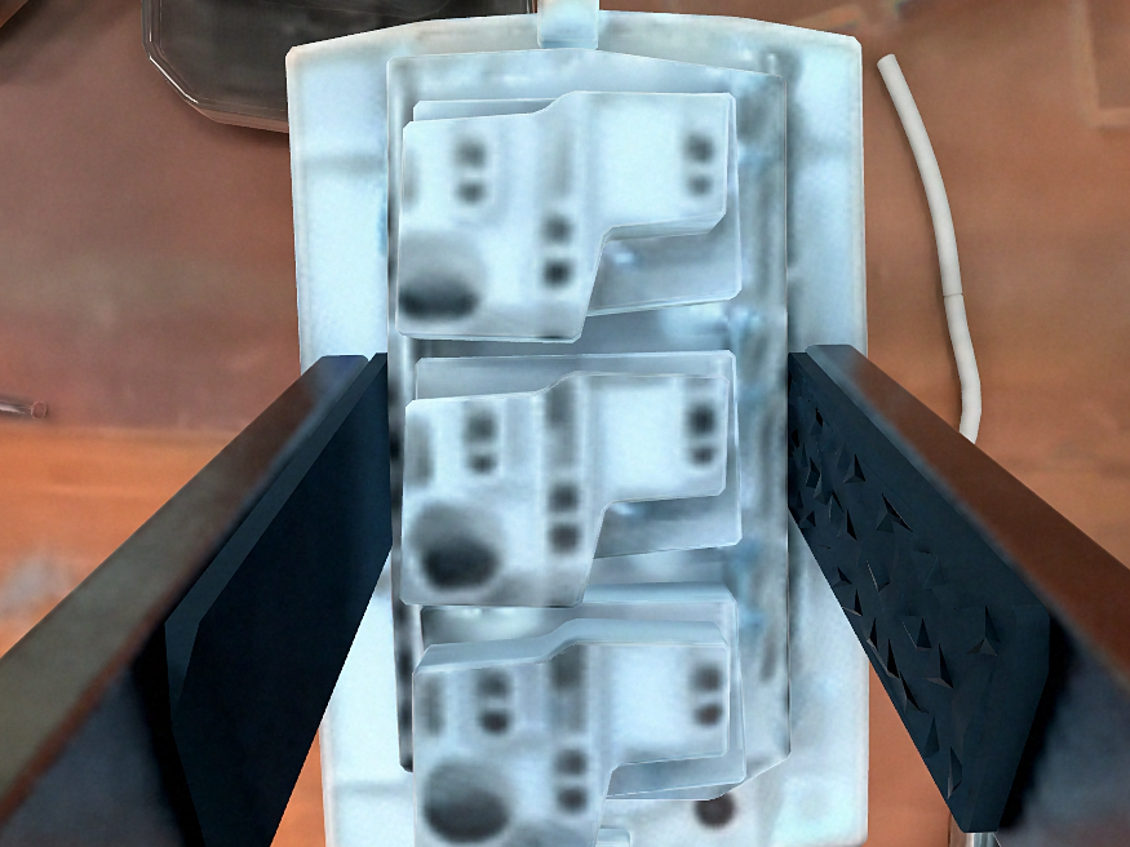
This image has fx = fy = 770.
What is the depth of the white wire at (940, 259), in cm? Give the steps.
Actual span ≈ 7.3 cm
Endpoints: (895, 58), (978, 426)
Span in pixels = √((978 − 895)² + (426 − 58)²) = 377 px
Distance from the camera = focal length × actual span ÷ span in pixels = 770 × 7.3 ÷ 377 = 14.9 cm
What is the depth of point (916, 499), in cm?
5.8
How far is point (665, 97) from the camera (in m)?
0.07
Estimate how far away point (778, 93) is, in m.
0.09
